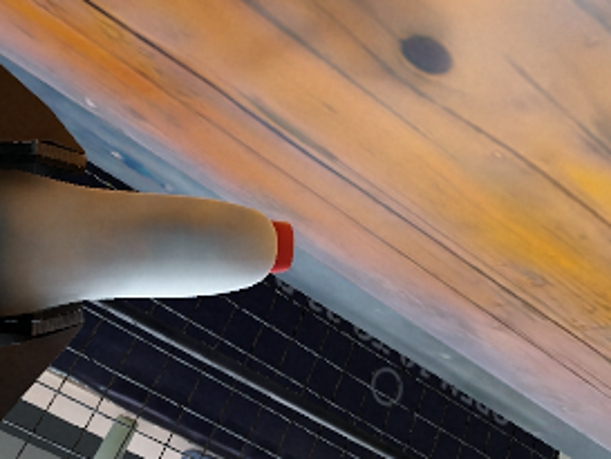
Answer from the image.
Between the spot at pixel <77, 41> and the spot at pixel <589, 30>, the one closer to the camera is the spot at pixel <589, 30>.
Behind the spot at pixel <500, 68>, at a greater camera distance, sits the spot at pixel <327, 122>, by 58 mm.
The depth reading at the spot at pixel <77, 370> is 984 mm.
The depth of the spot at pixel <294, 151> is 284 mm.
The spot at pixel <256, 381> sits 1002 mm from the camera.
